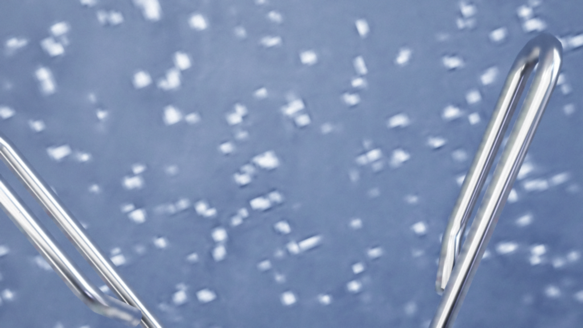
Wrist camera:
<question>quick q: the spot at (543, 74) farther from cam than the spot at (141, 301)?</question>
<answer>No</answer>
<question>Measure the spot at (508, 162) to the spot at (141, 301), straight line. Measure in centimetres. A rough figure will do.</question>
<answer>About 8 centimeters</answer>
<question>The spot at (508, 162) is less than 5 centimeters from camera, true?</question>
<answer>No</answer>
<question>Measure the spot at (439, 278) to the spot at (543, 74), straight line. Measure in centimetres. A rough figure will do.</question>
<answer>About 4 centimeters</answer>
